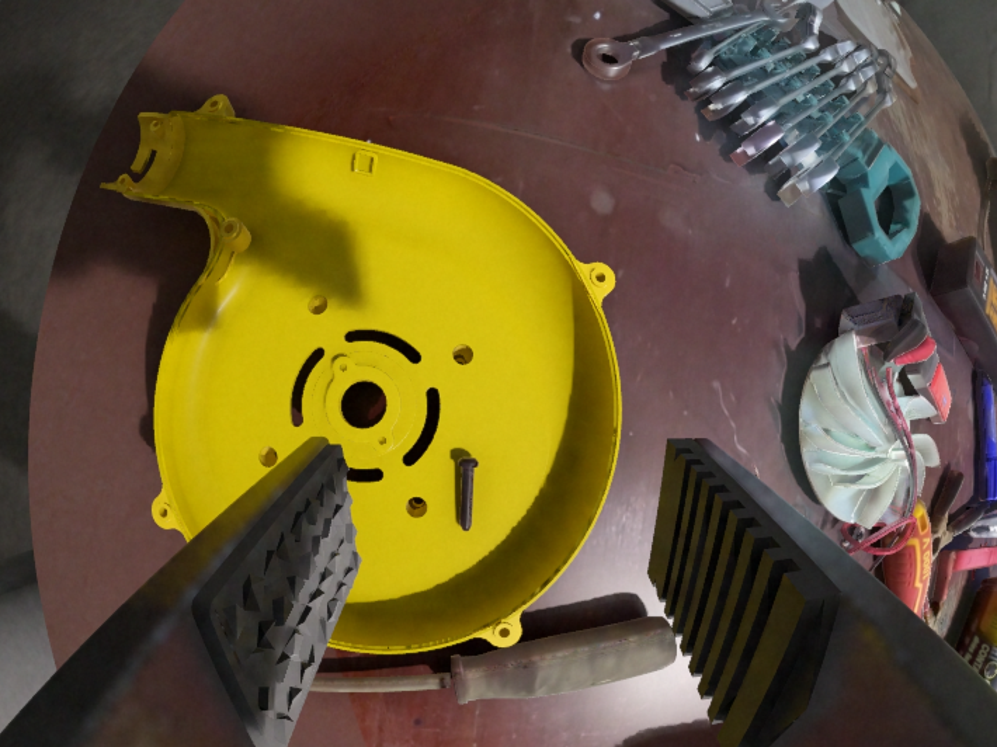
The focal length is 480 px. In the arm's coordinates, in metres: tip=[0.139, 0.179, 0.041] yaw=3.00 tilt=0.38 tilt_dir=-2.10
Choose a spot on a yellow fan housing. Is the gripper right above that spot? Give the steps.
Yellow fan housing: at (319, 208)
Going straight down, the gripper lands at: (466, 471)
Gap right in the picture ≈ -0.056 m
Gap up in the picture ≈ 0.092 m
Picture right, in the arm's axes = (cos(yaw), sin(yaw)) = (cos(3.00), sin(3.00)) = (-0.990, 0.141)
Picture up, in the arm's axes = (-sin(yaw), cos(yaw)) = (-0.141, -0.990)
Move = gap right * picture right + gap up * picture up = -0.056 * (-0.990, 0.141) + 0.092 * (-0.141, -0.990) = (0.042, -0.099) m
Target = tip + move = (0.139, 0.179) + (0.042, -0.099) = (0.181, 0.080) m
Length of the move = sqrt(0.042^2 + (-0.099)^2) = 0.108 m
Lined up (within 0.02 m)? 0.108 >= 0.02, so no
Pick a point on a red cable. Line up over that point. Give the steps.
Red cable: at (913, 518)
Going straight down, the gripper lands at: (466, 471)
Gap right in the picture ≈ 0.225 m
Gap up in the picture ≈ -0.034 m
Picture right, in the arm's axes = (cos(yaw), sin(yaw)) = (cos(3.00), sin(3.00)) = (-0.990, 0.141)
Picture up, in the arm's axes = (-sin(yaw), cos(yaw)) = (-0.141, -0.990)
Move = gap right * picture right + gap up * picture up = 0.225 * (-0.990, 0.141) + (-0.034) * (-0.141, -0.990) = (-0.218, 0.065) m
Target = tip + move = (0.139, 0.179) + (-0.218, 0.065) = (-0.079, 0.244) m
Length of the move = sqrt((-0.218)^2 + 0.065^2) = 0.227 m
Lined up already (within 0.02 m)? 0.227 >= 0.02, so no
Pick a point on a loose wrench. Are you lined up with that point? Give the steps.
Loose wrench: at (625, 48)
Going straight down, the gripper lands at: (466, 471)
Gap right in the picture ≈ 0.075 m
Gap up in the picture ≈ 0.210 m
Picture right, in the arm's axes = (cos(yaw), sin(yaw)) = (cos(3.00), sin(3.00)) = (-0.990, 0.141)
Picture up, in the arm's axes = (-sin(yaw), cos(yaw)) = (-0.141, -0.990)
Move = gap right * picture right + gap up * picture up = 0.075 * (-0.990, 0.141) + 0.210 * (-0.141, -0.990) = (-0.104, -0.197) m
Target = tip + move = (0.139, 0.179) + (-0.104, -0.197) = (0.035, -0.018) m
Length of the move = sqrt((-0.104)^2 + (-0.197)^2) = 0.223 m
Lined up (within 0.02 m)? 0.223 >= 0.02, so no
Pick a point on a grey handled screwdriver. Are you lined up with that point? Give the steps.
Grey handled screwdriver: at (621, 640)
Going straight down, the gripper lands at: (466, 471)
Gap right in the picture ≈ 0.060 m
Gap up in the picture ≈ -0.069 m
Picture right, in the arm's axes = (cos(yaw), sin(yaw)) = (cos(3.00), sin(3.00)) = (-0.990, 0.141)
Picture up, in the arm's axes = (-sin(yaw), cos(yaw)) = (-0.141, -0.990)
Move = gap right * picture right + gap up * picture up = 0.060 * (-0.990, 0.141) + (-0.069) * (-0.141, -0.990) = (-0.050, 0.077) m
Target = tip + move = (0.139, 0.179) + (-0.050, 0.077) = (0.089, 0.256) m
Length of the move = sqrt((-0.050)^2 + 0.077^2) = 0.092 m
Lined up (within 0.02 m)? 0.092 >= 0.02, so no
